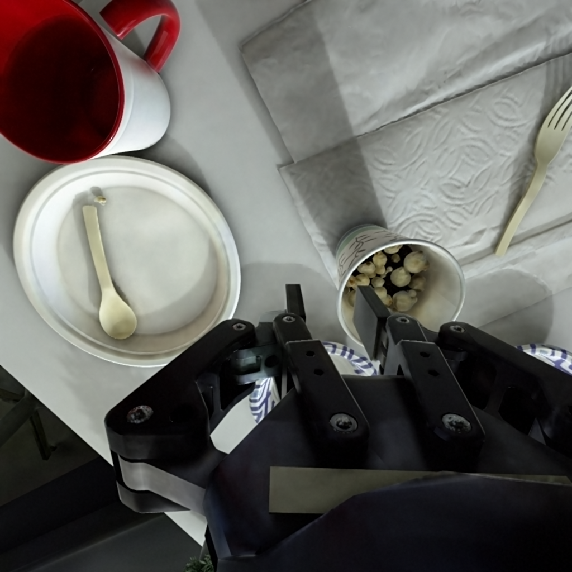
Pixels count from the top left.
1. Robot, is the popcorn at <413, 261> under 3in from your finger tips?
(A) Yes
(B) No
B
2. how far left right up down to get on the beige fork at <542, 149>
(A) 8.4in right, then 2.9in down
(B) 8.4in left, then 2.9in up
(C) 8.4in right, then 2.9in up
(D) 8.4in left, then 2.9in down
C
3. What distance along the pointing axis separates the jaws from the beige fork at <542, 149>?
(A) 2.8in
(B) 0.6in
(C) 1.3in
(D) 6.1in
D
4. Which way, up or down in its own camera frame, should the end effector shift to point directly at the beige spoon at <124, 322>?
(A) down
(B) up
A
